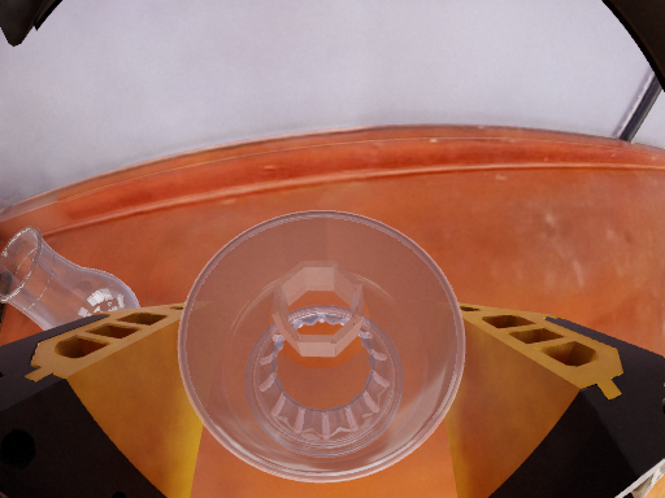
Work out how far the clear glass oil lamp @ (250, 328) is from point (165, 474). Answer in inches.
1.7
What's the depth of the clear glass oil lamp @ (250, 328) in this frame? Answer in inches.
2.4
please estimate depth for point (505, 496)
Answer in inches.
1.5
Along the viewing direction, how far away is point (478, 323)? Answer in inches.
2.5
Can you tell how far point (574, 442) is from the camera? Answer in inches.
1.0
Which would the camera see as farther away: point (530, 445) or point (187, 413)?
point (187, 413)
Looking at this photo, what's the depth of point (165, 474)? Answer in inches.
2.0
Checking: how far is point (139, 315) from my camera right now? Answer in inches.
2.7
